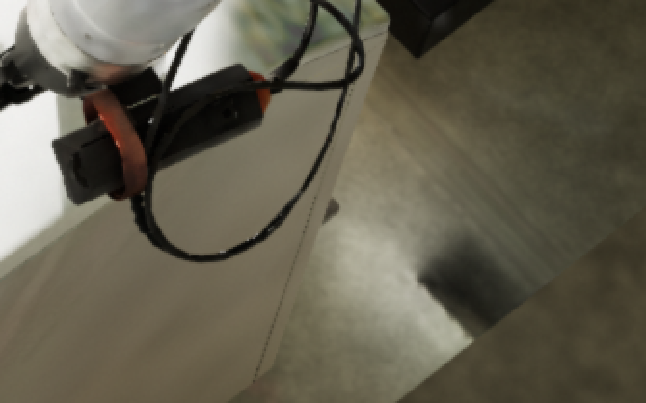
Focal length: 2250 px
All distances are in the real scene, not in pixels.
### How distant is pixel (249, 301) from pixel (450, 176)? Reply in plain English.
~0.55 metres

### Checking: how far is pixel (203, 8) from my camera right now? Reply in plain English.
Roughly 1.23 metres.

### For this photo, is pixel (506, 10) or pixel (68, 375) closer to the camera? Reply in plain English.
Pretty sure it's pixel (68, 375).

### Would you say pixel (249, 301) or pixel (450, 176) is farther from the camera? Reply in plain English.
That would be pixel (450, 176).

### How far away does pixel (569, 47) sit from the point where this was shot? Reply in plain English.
Roughly 2.87 metres.

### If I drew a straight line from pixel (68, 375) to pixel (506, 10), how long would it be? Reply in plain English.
approx 1.05 metres

